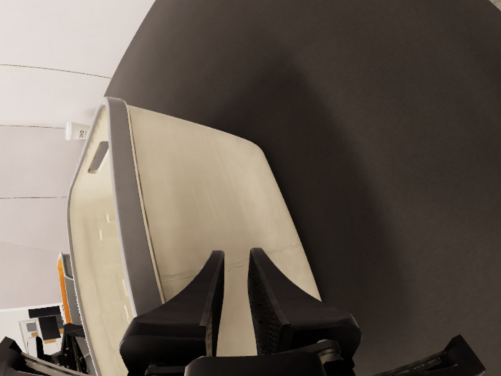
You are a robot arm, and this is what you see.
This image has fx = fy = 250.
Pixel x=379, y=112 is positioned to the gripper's right.
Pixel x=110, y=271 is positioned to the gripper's left.
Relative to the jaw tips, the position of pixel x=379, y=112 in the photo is higher.
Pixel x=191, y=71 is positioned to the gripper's left.
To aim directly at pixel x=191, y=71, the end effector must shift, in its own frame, up.
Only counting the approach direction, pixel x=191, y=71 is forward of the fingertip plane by 15.0 inches.
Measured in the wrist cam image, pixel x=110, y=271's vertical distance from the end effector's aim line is 5.6 inches down.
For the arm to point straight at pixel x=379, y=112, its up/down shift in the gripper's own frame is 3.3 inches up.
